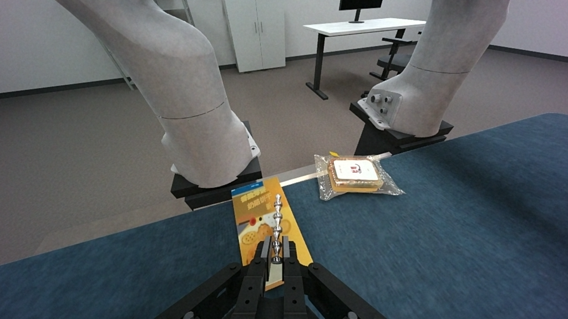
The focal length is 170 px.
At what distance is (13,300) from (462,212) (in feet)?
2.195

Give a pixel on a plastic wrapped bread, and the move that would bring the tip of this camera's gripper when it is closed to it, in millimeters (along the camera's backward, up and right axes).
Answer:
[344, 174], offset (-139, 64, 120)

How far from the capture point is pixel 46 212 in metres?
1.147

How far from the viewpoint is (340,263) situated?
0.772 ft

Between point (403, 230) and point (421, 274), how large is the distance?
0.059 meters

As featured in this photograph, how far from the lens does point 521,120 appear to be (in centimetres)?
47.1

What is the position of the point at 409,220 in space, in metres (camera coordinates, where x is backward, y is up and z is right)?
(-0.276, -0.102, 0.209)

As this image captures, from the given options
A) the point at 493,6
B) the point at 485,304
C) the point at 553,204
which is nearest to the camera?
the point at 485,304

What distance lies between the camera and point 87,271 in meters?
0.239

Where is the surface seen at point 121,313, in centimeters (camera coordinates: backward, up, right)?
(-20.5, -19.0, -20.1)

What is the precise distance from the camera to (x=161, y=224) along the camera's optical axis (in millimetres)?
286

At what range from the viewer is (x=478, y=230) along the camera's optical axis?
0.856 ft

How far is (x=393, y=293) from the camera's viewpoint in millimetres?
210

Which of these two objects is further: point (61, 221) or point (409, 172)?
point (61, 221)

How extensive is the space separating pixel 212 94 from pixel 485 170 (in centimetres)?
54.5

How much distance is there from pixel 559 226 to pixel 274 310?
1.545ft

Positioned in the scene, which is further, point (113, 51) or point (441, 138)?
point (441, 138)

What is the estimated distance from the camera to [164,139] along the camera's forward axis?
0.286m
